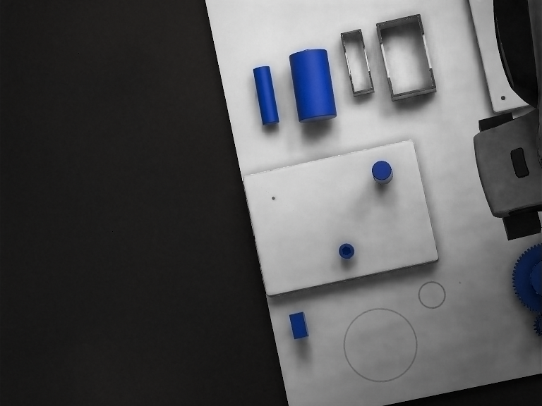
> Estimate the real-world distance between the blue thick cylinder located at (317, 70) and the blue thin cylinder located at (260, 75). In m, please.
0.05 metres
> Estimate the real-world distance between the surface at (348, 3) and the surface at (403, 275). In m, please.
0.24 metres
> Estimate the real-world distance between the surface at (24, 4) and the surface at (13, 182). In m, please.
0.16 metres
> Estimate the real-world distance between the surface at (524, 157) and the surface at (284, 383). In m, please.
0.35 metres
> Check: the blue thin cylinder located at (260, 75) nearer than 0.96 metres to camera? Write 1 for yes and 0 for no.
0
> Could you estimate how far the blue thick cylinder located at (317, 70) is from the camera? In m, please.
1.43 metres
